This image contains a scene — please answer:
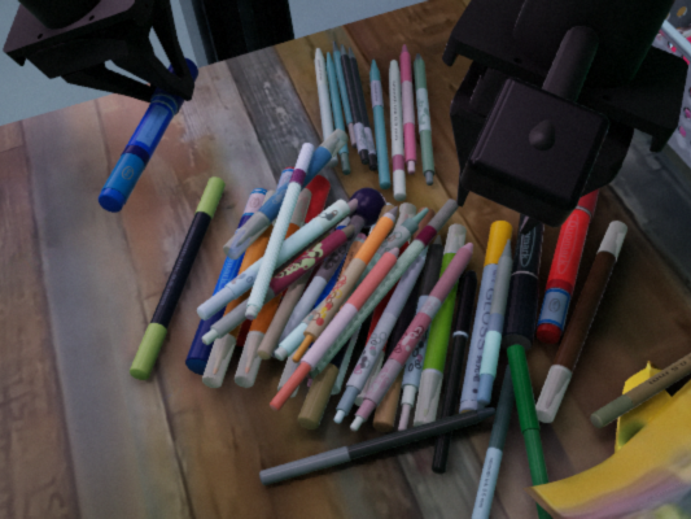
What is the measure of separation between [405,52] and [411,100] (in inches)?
2.34

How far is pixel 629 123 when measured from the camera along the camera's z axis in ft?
1.207

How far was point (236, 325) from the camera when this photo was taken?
52.4cm

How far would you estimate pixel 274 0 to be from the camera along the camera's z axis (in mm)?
915

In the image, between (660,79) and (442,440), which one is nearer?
(660,79)

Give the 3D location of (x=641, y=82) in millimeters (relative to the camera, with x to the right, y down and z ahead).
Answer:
(128, -77, 384)

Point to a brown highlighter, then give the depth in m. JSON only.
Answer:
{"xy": [569, 353], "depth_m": 0.516}

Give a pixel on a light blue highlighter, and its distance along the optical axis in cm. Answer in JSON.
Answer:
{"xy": [234, 244], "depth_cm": 55.8}

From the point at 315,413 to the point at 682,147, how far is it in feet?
0.979

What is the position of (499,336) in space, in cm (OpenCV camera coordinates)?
(9.1, 4.5, 52.0)

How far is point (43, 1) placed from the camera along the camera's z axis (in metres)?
0.488

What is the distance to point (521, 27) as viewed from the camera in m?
0.378

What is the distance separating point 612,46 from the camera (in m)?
0.357

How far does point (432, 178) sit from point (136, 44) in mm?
228

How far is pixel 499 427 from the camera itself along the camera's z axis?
494 millimetres

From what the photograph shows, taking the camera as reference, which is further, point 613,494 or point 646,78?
point 613,494

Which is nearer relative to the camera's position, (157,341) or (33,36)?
(33,36)

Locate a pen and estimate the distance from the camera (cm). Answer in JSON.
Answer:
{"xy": [491, 465], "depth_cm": 48.0}

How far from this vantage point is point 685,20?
639 mm

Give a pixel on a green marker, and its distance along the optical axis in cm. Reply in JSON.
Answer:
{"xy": [515, 357], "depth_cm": 51.2}

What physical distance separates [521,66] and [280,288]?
228 mm
